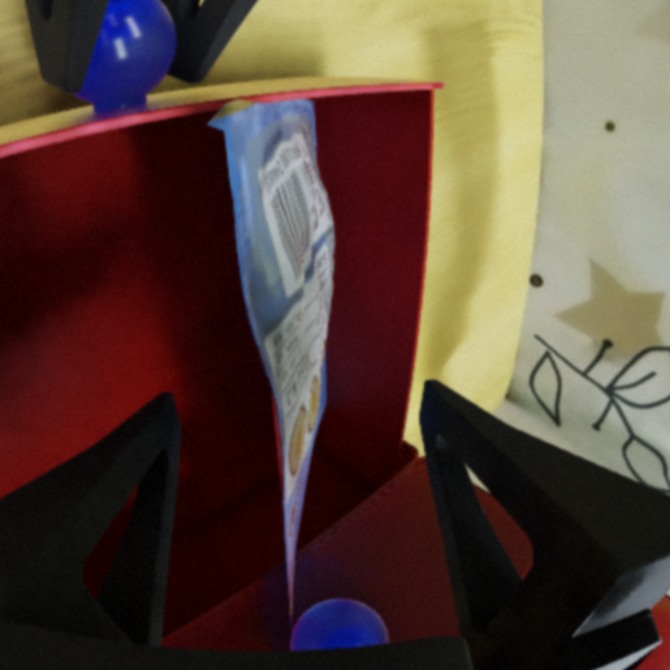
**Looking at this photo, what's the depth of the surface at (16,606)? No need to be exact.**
Approx. 4 centimeters

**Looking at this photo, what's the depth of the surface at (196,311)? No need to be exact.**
Approx. 18 centimeters

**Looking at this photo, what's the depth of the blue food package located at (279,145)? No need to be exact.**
Approx. 11 centimeters

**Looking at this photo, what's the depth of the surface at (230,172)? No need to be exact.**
Approx. 7 centimeters

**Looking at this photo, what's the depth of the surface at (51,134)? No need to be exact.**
Approx. 6 centimeters

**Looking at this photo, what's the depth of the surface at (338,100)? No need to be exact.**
Approx. 16 centimeters

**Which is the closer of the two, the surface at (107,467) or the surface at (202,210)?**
The surface at (107,467)

